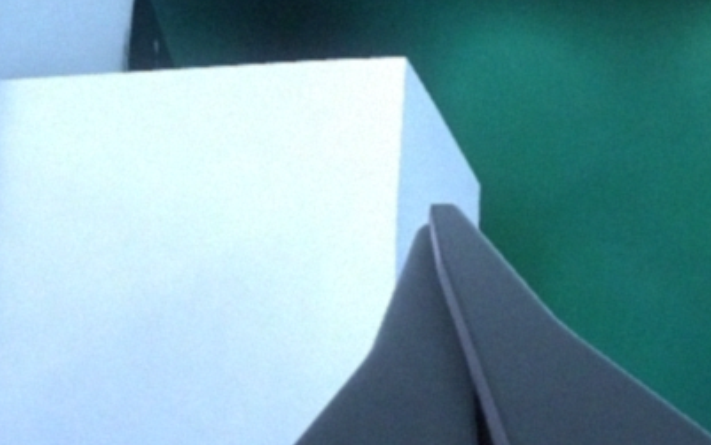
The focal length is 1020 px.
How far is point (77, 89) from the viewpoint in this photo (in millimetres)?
204

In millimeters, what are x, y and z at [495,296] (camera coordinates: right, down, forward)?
(11, 6, 84)

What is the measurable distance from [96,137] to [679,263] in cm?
37.2

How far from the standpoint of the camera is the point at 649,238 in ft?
1.667

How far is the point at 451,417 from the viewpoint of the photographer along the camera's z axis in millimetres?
70

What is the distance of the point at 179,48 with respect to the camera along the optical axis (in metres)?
0.544

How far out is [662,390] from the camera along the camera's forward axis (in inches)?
19.04

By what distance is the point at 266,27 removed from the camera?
1.798 feet

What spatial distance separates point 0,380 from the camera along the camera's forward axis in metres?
0.186

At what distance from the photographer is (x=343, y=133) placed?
0.192 m

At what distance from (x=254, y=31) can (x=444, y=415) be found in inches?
19.47

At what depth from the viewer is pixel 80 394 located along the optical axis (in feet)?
0.601

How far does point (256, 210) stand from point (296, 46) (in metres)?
0.366

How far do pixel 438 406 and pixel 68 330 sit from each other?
129mm

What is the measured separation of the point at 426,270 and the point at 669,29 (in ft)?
1.611

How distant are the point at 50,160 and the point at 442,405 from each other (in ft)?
0.477

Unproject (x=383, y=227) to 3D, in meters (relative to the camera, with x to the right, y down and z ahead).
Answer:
(0.005, 0.001, 0.186)

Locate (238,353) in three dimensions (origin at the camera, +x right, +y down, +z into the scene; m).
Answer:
(-0.021, 0.023, 0.181)
